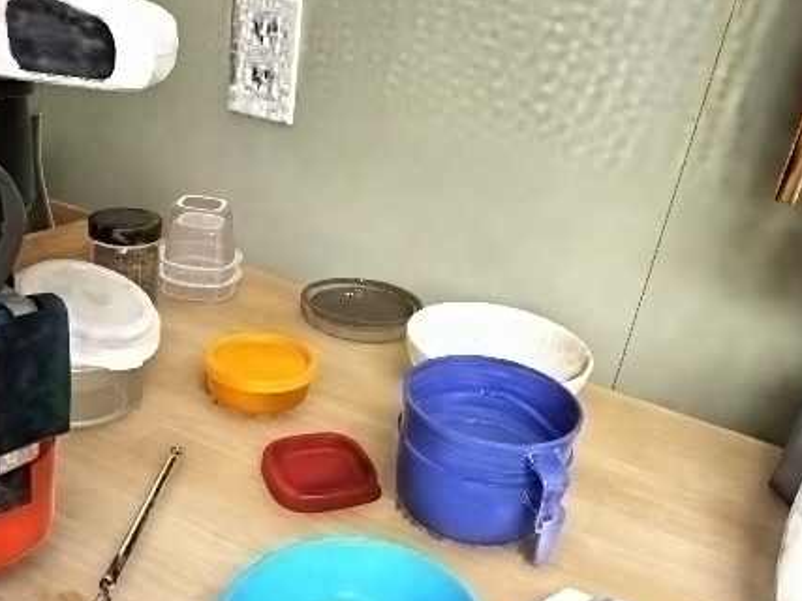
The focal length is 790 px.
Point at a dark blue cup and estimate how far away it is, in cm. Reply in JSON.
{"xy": [517, 416], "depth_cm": 51.7}
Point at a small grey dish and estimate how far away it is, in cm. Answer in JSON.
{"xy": [376, 316], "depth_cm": 71.5}
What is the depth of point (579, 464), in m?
0.56
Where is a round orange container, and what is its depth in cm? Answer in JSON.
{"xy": [260, 374], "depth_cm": 55.0}
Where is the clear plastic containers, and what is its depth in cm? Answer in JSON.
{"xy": [216, 258], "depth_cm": 69.0}
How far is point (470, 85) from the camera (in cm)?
64.7
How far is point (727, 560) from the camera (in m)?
0.49
